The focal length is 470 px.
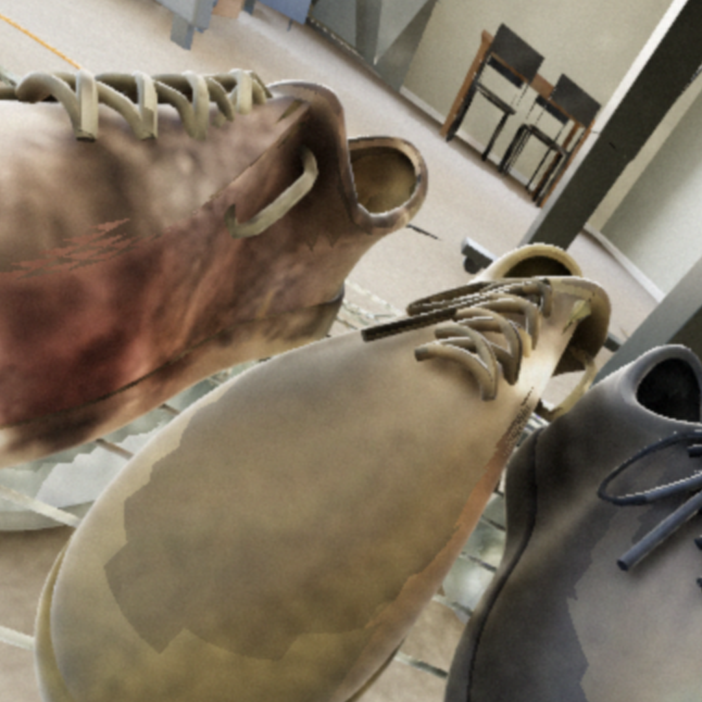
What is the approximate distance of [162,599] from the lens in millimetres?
79

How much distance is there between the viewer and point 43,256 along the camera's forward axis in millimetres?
132

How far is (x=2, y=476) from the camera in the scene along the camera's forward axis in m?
0.260

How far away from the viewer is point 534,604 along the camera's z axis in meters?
0.113

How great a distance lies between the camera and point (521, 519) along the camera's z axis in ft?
0.622

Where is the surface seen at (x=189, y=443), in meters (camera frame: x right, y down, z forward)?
(-0.032, 0.023, 0.106)

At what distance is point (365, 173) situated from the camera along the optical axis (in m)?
0.281

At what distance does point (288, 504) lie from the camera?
0.093 m

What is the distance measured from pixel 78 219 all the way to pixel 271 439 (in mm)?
71

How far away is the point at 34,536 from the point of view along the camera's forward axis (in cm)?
28.0

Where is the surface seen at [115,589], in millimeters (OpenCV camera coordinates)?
(-40, 44, 82)

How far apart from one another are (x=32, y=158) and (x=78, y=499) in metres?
0.208

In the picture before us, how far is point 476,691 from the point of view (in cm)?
10.5

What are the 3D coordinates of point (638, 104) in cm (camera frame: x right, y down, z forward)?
(60.7, -46.2, 104.3)
